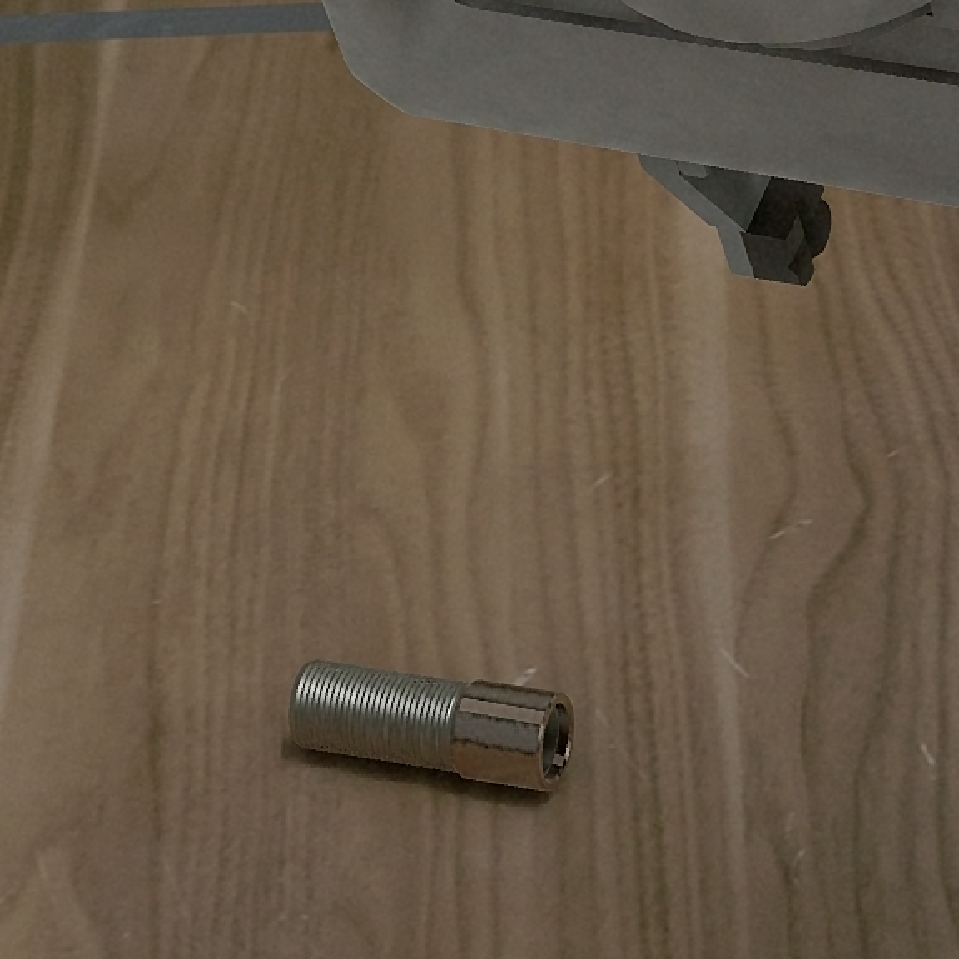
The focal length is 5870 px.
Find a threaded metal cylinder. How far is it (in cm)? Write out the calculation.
Pixel: (322, 701)
Endpoints: (289, 700), (572, 744)
Size in pixels = sqrt((572 - 289)**2 + (744 - 700)**2) = 286 px
Physical size ~ 6.6 cm
Distance = focal length * physical size / size in pixels = 5870 * 6.6 / 286 = 135.5 cm
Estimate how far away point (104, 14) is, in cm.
172.5
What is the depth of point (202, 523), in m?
1.468
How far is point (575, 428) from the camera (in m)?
1.495
